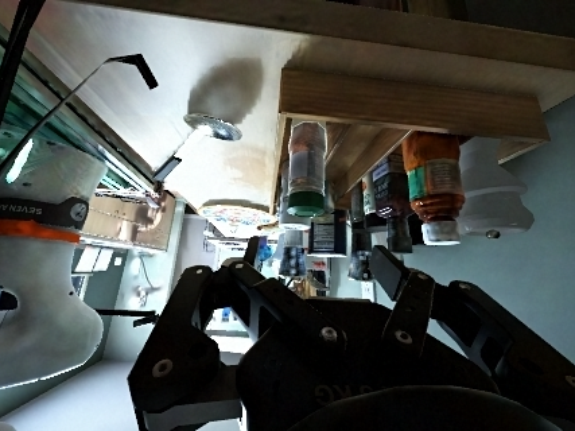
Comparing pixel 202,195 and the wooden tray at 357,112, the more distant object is pixel 202,195.
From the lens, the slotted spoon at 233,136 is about 26.9 cm away.
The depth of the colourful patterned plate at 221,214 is 73.5 cm.
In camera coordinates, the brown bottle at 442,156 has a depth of 20.5 cm.
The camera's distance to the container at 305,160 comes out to 22.0 cm.
